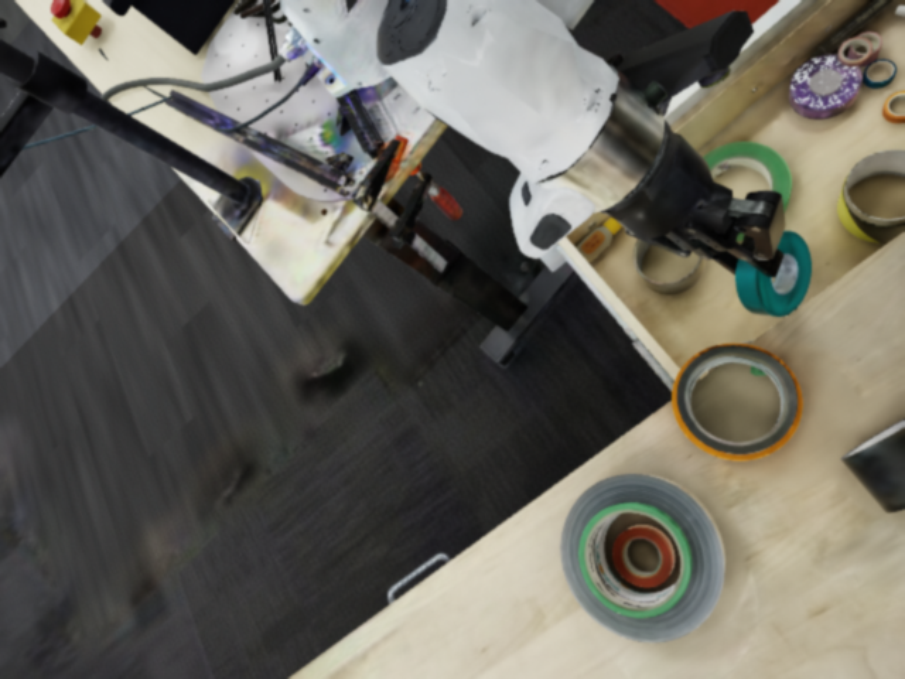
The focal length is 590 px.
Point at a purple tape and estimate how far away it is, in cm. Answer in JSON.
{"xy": [816, 84], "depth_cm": 70.5}
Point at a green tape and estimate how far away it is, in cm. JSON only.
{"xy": [680, 538], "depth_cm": 48.4}
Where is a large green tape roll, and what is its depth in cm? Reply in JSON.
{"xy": [737, 154], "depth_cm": 72.2}
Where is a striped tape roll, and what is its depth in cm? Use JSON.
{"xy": [857, 219], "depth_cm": 63.7}
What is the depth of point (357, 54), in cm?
72.2
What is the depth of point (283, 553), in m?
1.782
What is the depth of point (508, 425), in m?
1.565
